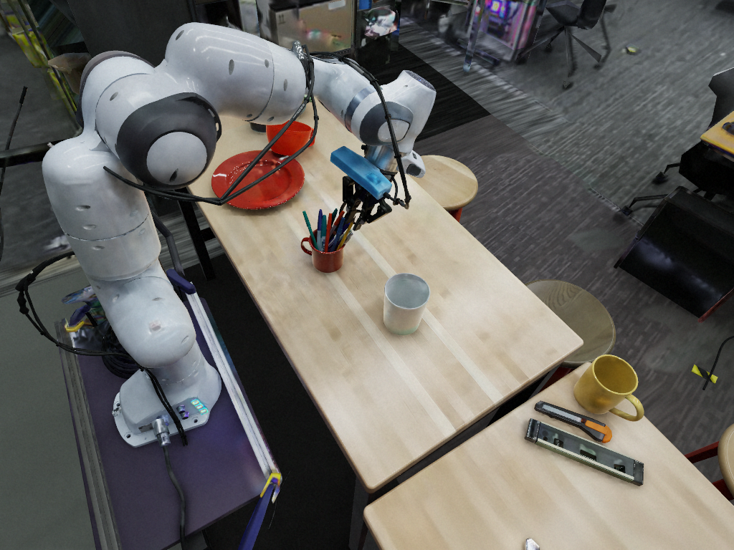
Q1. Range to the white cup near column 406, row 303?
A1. Depth: 107.0 centimeters.

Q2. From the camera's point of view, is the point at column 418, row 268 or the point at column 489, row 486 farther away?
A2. The point at column 418, row 268 is the more distant one.

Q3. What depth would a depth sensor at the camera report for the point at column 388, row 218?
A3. The depth is 127.2 centimeters.

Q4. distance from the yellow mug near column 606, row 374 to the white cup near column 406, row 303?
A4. ~44.8 centimeters

